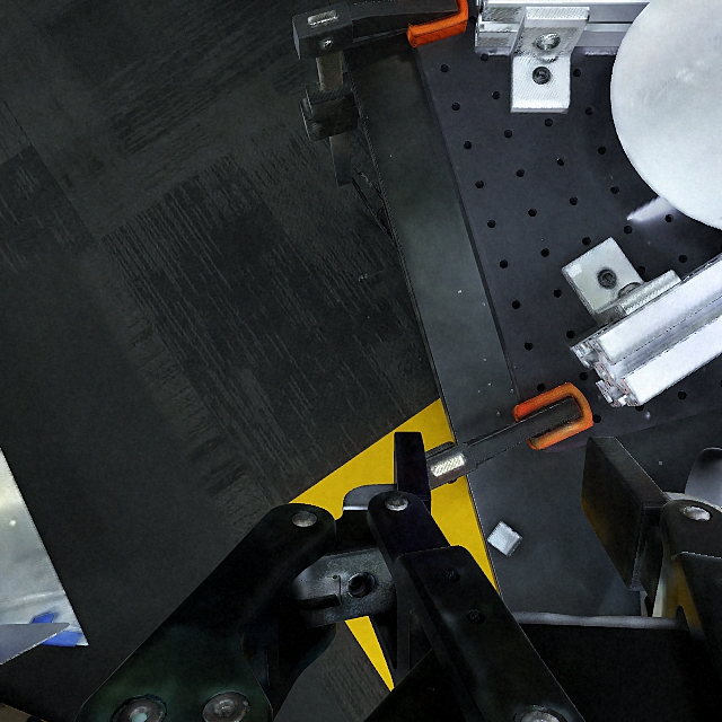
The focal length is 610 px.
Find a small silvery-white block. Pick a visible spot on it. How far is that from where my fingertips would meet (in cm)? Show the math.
Where the fingertips would meet: at (500, 462), depth ≈ 16.9 cm
Small silvery-white block: at (501, 542), depth ≈ 35.5 cm
Forward = object depth - fingertip depth = 35.5 - 16.9 = 18.6 cm
Right of the fingertips ≈ 4.3 cm
Down from the fingertips ≈ 7.7 cm
Total distance = sqrt(forward^2 + right^2 + down^2) = sqrt(18.6^2 + 4.3^2 + 7.7^2) = 20.6 cm
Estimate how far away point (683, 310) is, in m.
0.312
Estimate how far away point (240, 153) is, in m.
1.171
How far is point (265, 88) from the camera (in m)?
1.184
